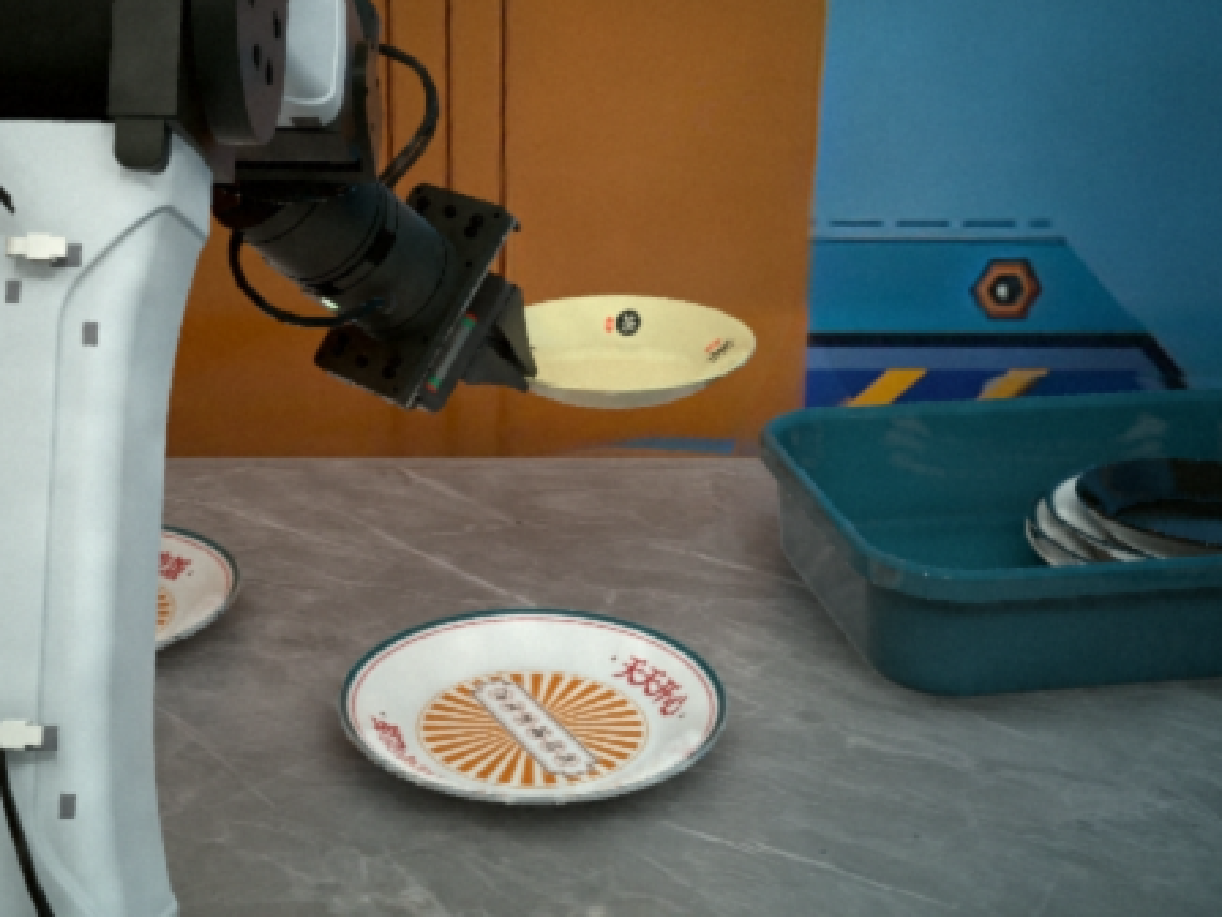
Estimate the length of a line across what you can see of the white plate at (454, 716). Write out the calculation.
True size ≈ 17.7 cm
Opposite edges: (336, 706), (728, 706)
Apparent size = 728 - 336 = 392 px
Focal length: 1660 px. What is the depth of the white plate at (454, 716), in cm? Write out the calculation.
Depth = focal length · true size / apparent size = 1660 · 17.7 / 392 = 75.0 cm
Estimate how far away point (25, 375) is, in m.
0.359
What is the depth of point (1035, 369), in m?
1.132
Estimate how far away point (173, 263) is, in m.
0.383
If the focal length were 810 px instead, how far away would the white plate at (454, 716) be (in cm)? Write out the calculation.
Depth = focal length · true size / apparent size = 810 · 17.7 / 392 = 36.6 cm
